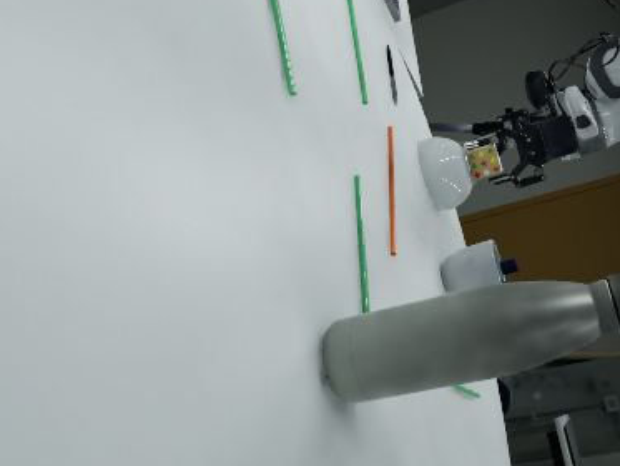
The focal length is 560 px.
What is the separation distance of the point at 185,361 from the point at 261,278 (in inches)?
4.13

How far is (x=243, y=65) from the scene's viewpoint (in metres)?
0.465

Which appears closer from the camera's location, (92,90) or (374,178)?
(92,90)

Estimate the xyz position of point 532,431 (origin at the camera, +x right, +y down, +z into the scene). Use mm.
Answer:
(1044, 933, 2542)

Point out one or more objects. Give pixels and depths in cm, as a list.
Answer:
- grey bottle (436, 340): 40.7 cm
- patterned cube (487, 163): 101.3 cm
- white bowl (444, 180): 100.5 cm

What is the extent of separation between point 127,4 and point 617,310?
0.373 metres

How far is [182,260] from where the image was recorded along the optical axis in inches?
13.01

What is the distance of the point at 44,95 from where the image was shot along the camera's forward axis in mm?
273

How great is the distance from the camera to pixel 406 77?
112.7cm

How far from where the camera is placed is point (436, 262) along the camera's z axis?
93.7 centimetres

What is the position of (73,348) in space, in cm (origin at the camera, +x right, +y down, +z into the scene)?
(-9.7, 4.8, 25.2)

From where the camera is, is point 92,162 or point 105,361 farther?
point 92,162

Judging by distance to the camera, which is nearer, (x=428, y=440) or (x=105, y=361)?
(x=105, y=361)

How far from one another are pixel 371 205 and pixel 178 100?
35.6 centimetres

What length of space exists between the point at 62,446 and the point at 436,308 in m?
0.267

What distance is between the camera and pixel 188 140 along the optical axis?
36.7cm

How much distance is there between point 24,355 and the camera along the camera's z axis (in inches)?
9.10

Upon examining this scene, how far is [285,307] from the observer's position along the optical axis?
42.4 cm
